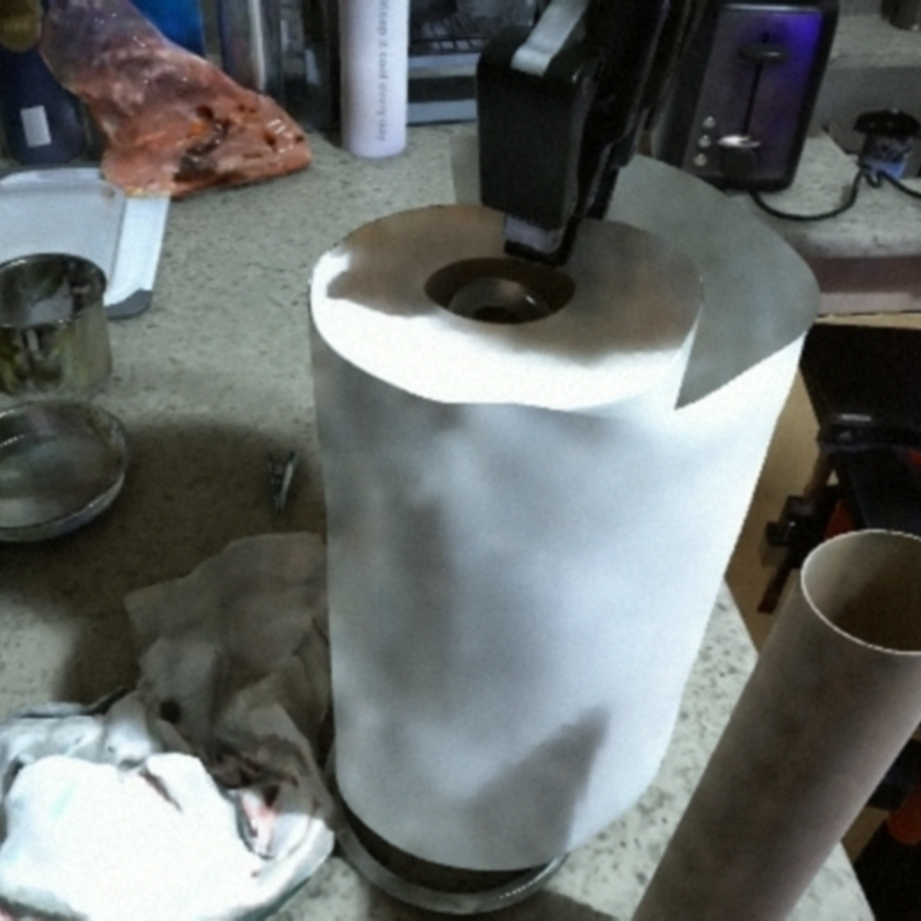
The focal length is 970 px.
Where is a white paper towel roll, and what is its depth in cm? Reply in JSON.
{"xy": [581, 542], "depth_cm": 30.0}
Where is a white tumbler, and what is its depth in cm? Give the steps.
Location: (383, 88)
Opposite edges: (341, 79), (406, 79)
Size in pixels = 406 - 341 = 65 px
Actual size ≈ 7.0 cm
Distance = focal length × actual size / size in pixels = 970 × 7.0 / 65 = 104.5 cm
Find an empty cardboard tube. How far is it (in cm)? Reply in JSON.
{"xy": [813, 740], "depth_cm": 27.6}
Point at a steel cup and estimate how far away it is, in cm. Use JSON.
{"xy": [74, 355], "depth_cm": 74.9}
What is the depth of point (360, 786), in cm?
45.0
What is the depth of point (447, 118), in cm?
115.0
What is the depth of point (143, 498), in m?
0.691
